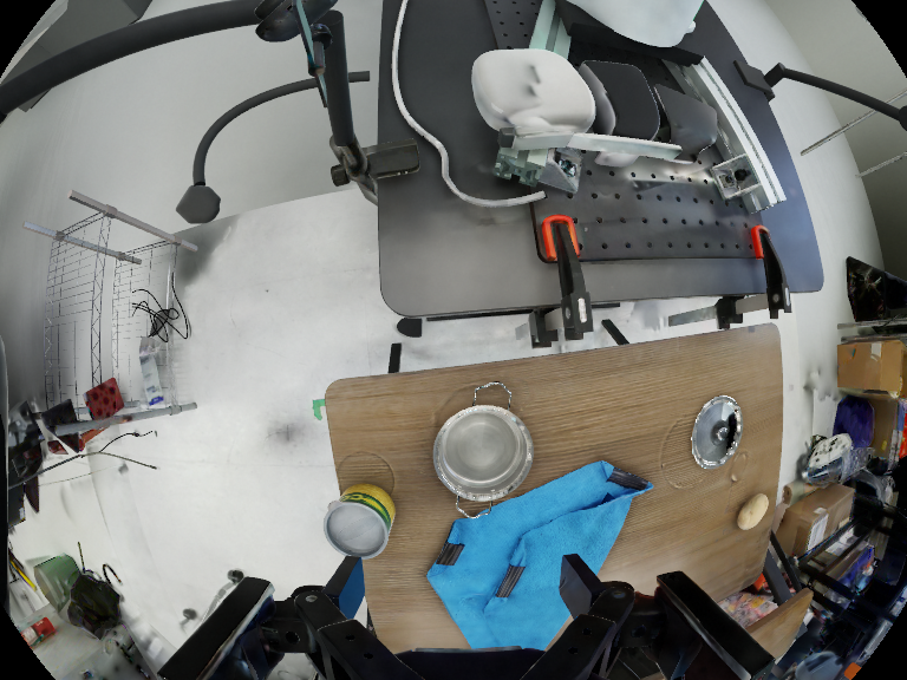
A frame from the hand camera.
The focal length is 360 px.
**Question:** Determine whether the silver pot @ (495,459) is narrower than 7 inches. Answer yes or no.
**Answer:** Yes

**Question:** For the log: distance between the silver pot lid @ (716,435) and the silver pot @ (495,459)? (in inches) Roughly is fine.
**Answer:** Estimated: 12 inches.

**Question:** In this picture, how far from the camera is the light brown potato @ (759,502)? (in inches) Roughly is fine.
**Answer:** I'd say 14 inches.

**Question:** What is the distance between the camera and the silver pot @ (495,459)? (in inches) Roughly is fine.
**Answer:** 14 inches, roughly.

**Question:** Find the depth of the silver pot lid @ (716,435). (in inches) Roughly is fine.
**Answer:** The depth is 14 inches.

